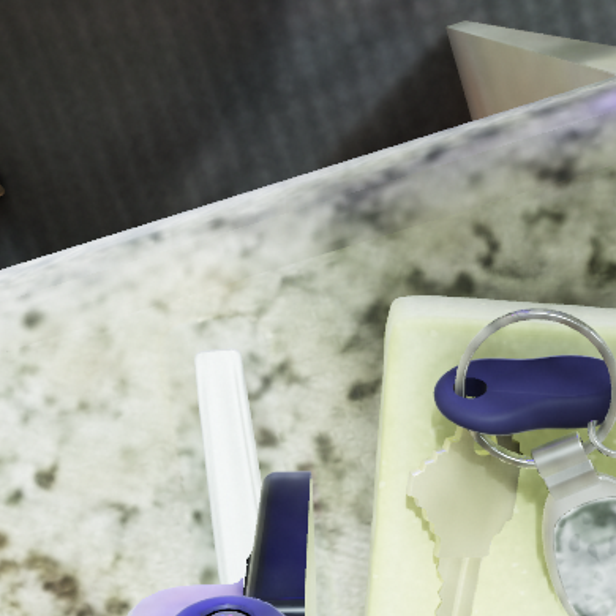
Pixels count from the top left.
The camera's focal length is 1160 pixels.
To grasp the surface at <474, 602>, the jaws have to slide left.
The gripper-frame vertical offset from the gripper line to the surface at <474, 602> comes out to 3.9 cm down.
